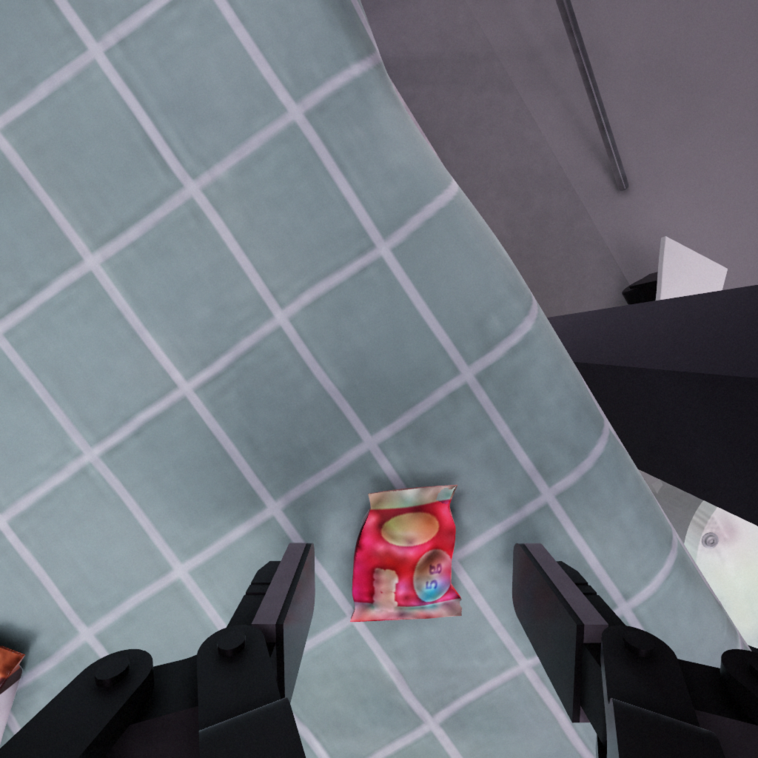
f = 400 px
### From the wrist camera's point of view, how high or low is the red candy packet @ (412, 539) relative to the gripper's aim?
0.9 centimeters up.

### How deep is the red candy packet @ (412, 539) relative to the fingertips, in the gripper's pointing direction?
About 0.5 centimeters.

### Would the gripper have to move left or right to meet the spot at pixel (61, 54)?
Left.

